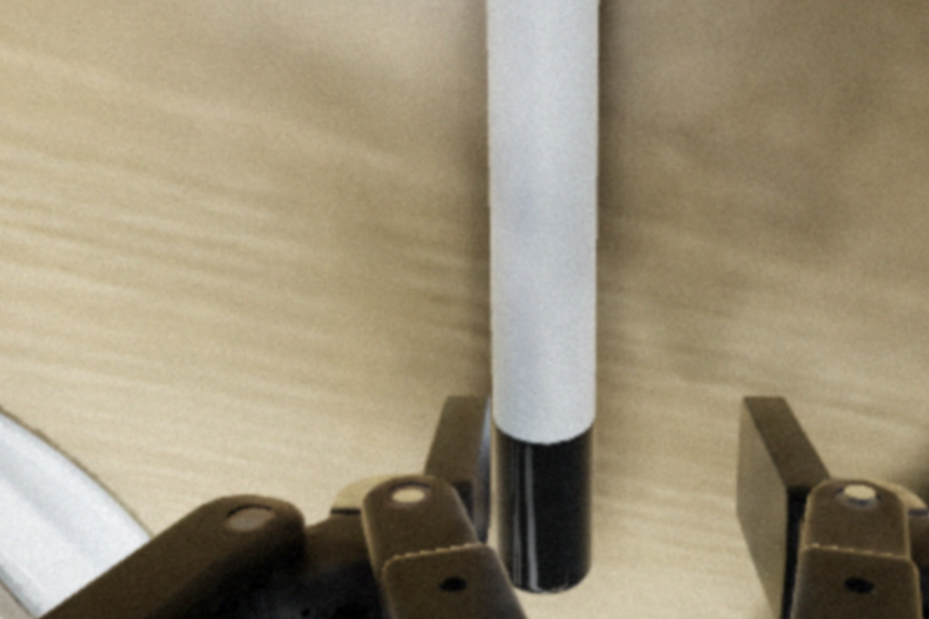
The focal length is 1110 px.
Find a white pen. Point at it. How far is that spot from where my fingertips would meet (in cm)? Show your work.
Where the fingertips would meet: pixel (613, 445), depth ~ 18.5 cm
White pen: pixel (536, 134), depth ~ 16.5 cm
Ahead = object depth - fingertip depth = 16.5 - 18.5 = -2.0 cm
Right of the fingertips ~ -1.3 cm
Down from the fingertips ~ -4.8 cm
Straight-line distance = sqrt(ahead**2 + right**2 + down**2) = sqrt((-2.0)**2 + (-1.3)**2 + (-4.8)**2) = 5.4 cm
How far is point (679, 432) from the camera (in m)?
0.213
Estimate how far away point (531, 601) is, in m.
0.234
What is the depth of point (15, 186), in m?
0.185
